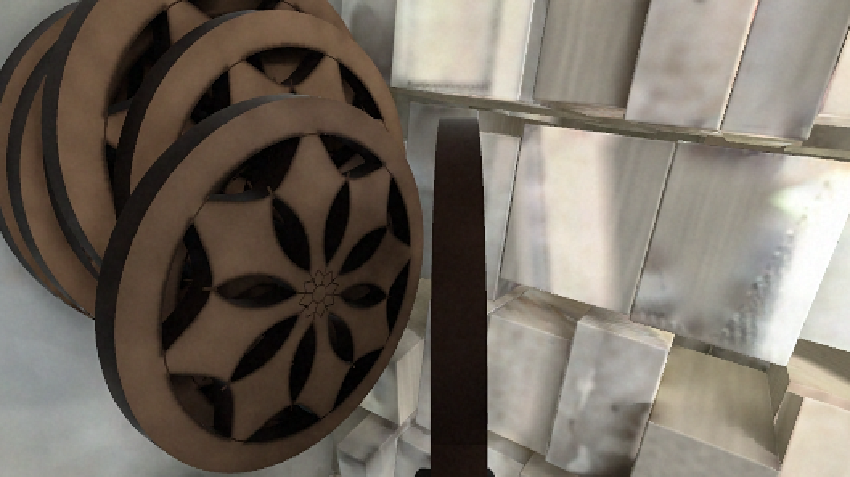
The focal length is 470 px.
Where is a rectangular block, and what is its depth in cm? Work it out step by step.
Location: (757, 265)
Edge pixels: (716, 346), (773, 152)
Size in the image = √((773 - 716)² + (346 - 152)²) = 202 px
Actual size ≈ 8.0 cm
Distance from the camera = focal length · actual size / size in the image = 470 · 8.0 / 202 = 18.6 cm
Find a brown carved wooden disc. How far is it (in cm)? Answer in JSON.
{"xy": [466, 281], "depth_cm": 7.9}
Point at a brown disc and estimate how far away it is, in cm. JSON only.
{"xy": [68, 122], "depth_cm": 12.5}
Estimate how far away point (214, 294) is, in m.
0.14
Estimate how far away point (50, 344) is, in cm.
16.7
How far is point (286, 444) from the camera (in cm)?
18.0
